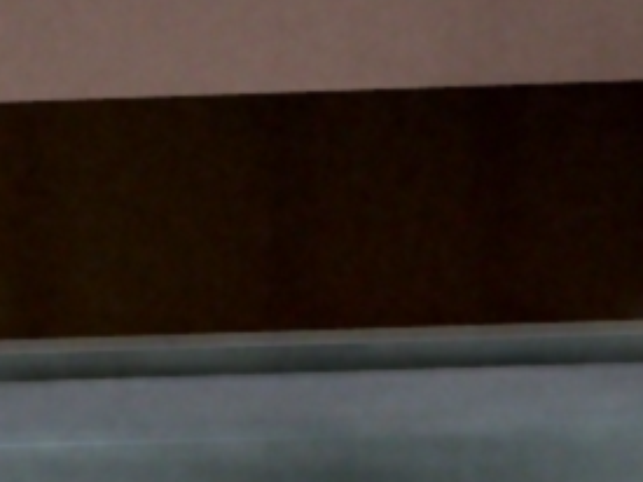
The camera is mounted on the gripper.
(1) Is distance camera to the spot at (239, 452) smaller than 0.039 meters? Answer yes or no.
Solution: No.
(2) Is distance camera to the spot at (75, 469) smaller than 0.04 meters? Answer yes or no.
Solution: No.
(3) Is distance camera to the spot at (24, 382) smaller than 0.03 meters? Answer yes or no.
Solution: No.
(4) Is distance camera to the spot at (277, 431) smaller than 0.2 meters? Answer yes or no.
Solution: Yes.
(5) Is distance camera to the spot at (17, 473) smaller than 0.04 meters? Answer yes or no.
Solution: No.
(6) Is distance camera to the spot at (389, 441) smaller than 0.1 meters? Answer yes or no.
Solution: Yes.
